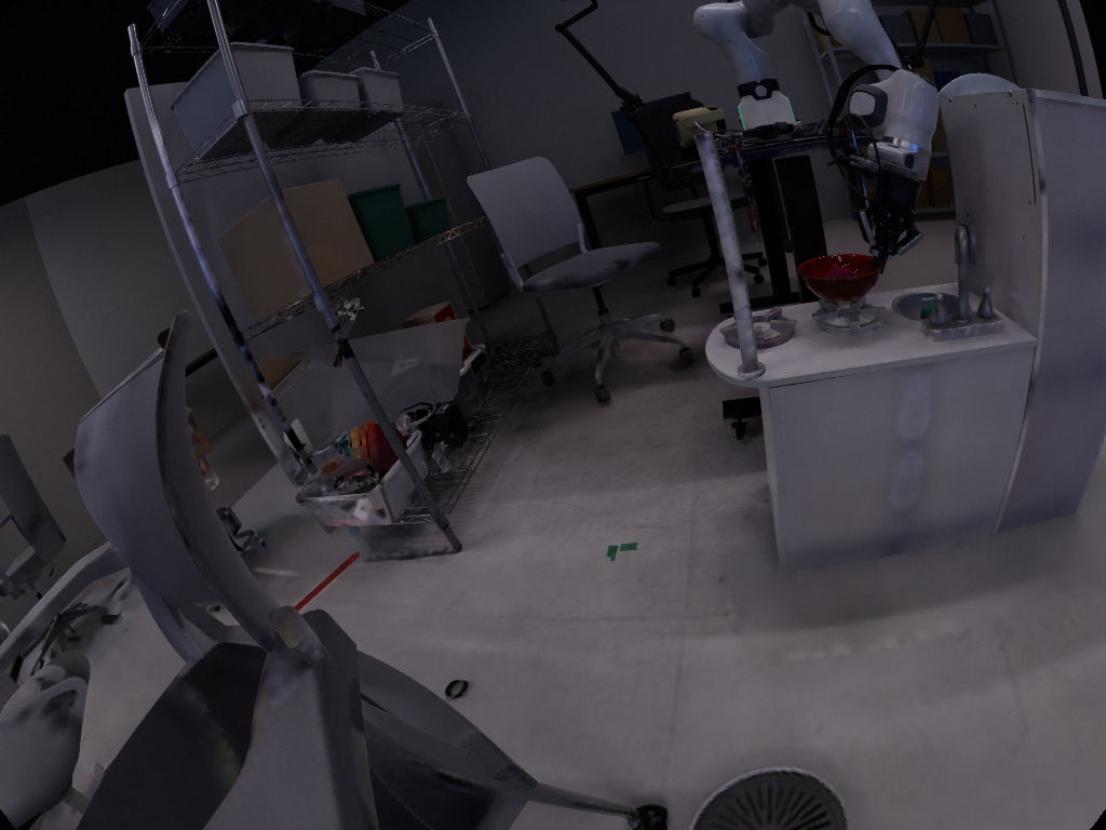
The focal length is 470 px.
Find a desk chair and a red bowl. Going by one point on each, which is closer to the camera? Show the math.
Desk chair: pixel (530, 211), depth ≈ 189.2 cm
Red bowl: pixel (868, 278), depth ≈ 59.7 cm
Compare the depths: 59.7 < 189.2
Answer: red bowl
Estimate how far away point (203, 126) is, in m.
0.793
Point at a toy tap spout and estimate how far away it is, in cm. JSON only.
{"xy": [960, 256], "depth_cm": 49.0}
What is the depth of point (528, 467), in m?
1.496
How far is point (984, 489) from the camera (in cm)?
59.8
